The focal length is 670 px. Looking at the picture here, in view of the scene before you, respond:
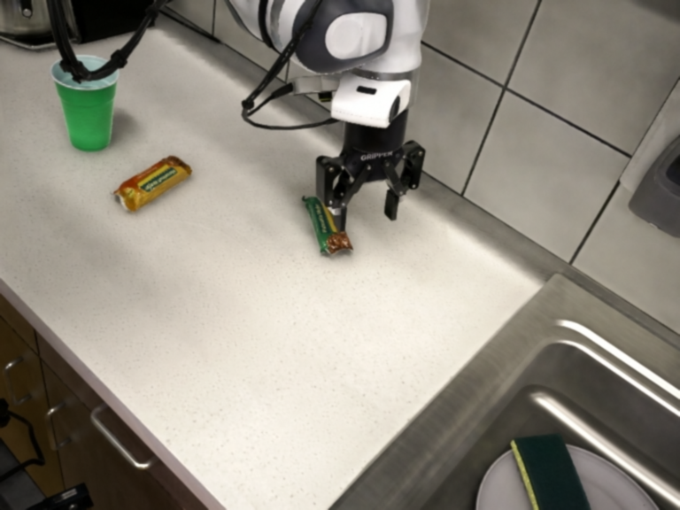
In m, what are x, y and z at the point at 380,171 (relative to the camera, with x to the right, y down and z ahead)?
(0.050, -0.104, 0.834)

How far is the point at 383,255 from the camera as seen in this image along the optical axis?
96.2 centimetres

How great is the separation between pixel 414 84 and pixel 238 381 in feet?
1.276

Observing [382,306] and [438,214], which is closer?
[382,306]

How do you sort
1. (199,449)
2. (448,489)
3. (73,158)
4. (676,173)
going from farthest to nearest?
(73,158), (448,489), (676,173), (199,449)

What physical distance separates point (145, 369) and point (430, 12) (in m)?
0.641

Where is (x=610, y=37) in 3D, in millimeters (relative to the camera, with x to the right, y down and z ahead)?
(337, -271, 836)

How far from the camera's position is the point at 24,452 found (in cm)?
131.0

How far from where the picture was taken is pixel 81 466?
1072 mm

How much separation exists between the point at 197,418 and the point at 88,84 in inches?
21.80

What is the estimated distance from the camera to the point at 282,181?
1.041 m

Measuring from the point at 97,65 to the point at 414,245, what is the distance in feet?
1.747

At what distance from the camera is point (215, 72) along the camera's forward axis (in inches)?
48.63

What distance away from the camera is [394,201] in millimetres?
874

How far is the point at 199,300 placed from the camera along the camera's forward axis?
837mm

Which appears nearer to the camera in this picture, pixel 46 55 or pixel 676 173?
pixel 676 173

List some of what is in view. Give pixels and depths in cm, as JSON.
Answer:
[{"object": "orange candy bar", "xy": [147, 182], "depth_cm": 93.9}, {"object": "green yellow sponge", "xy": [555, 467], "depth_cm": 87.4}]

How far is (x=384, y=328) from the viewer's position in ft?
2.830
